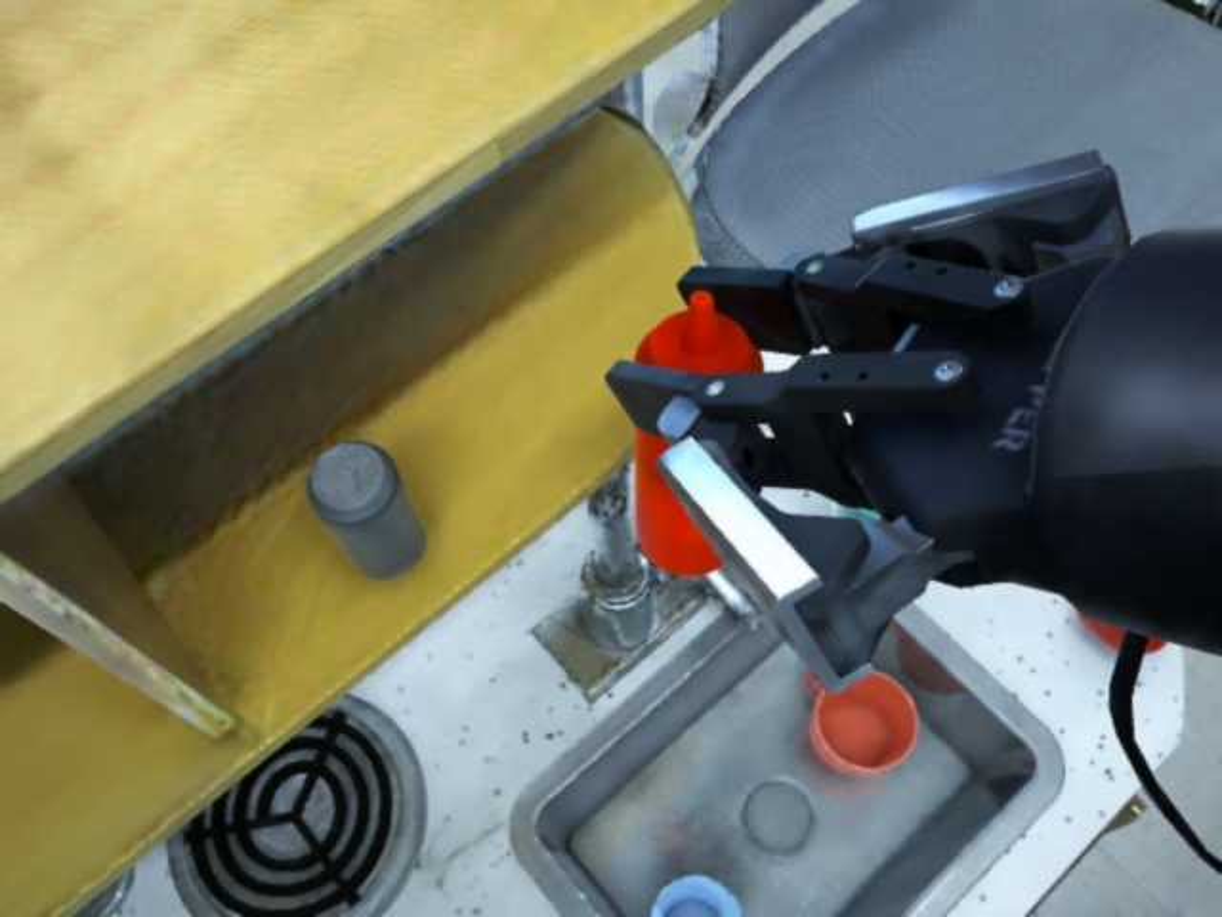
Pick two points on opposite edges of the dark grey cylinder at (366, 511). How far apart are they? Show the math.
True size ≈ 2.7 cm
Edge pixels: (328, 530), (407, 491)
Size in the image = √((407 − 328)² + (530 − 491)²) = 88 px
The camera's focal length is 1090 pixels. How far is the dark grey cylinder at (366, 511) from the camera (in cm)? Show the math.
Distance = focal length × true size / size in the image = 1090 × 2.7 / 88 = 33.4 cm
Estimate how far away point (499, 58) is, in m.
0.24
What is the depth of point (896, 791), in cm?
63.0
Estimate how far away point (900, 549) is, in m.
0.20
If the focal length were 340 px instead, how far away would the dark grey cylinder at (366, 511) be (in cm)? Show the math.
Distance = focal length × true size / size in the image = 340 × 2.7 / 88 = 10.4 cm
